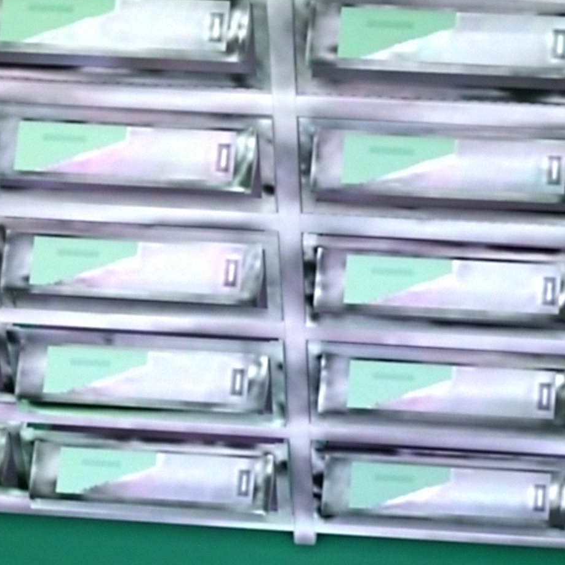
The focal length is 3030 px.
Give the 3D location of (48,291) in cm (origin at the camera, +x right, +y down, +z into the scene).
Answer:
(-6.2, 0.2, 80.1)

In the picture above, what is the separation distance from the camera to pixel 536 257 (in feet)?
2.597

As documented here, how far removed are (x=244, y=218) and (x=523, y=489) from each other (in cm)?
12.2

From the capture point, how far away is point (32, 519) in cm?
90.4

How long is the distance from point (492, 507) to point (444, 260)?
91 millimetres

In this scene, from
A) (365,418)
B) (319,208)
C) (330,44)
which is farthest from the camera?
(365,418)

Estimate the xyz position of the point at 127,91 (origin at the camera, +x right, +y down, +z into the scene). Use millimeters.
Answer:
(-39, -48, 765)

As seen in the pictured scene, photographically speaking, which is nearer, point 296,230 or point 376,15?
point 376,15

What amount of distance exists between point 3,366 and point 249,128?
0.125m

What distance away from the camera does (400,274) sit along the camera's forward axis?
794mm

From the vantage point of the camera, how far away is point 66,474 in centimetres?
86.2

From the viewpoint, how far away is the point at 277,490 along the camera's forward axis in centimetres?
87.0

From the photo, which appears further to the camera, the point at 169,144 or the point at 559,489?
the point at 559,489

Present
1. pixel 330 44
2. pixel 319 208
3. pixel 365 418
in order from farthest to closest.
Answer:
1. pixel 365 418
2. pixel 319 208
3. pixel 330 44

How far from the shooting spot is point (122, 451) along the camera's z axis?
863 mm

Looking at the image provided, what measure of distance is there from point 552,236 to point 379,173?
54 mm

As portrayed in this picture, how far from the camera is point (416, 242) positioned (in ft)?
2.603

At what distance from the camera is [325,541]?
894mm

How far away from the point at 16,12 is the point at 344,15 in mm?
81

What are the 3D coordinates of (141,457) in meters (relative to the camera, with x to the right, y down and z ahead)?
(-0.040, 0.050, 0.862)

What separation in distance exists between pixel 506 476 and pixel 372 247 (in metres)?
0.095

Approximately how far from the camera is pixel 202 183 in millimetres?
766

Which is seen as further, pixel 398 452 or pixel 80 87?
pixel 398 452
